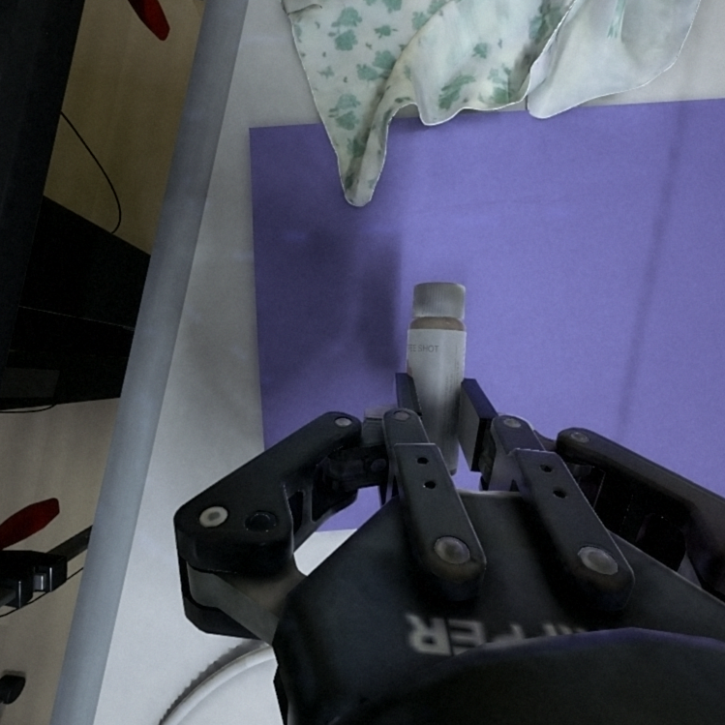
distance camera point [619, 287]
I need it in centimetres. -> approximately 25.7 cm
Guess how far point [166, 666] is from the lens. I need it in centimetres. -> approximately 25.2 cm
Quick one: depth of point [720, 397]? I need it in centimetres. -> approximately 25.5 cm
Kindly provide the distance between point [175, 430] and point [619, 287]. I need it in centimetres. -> approximately 29.8 cm
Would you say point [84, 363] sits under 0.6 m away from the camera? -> no
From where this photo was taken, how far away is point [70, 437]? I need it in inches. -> approximately 38.1 in
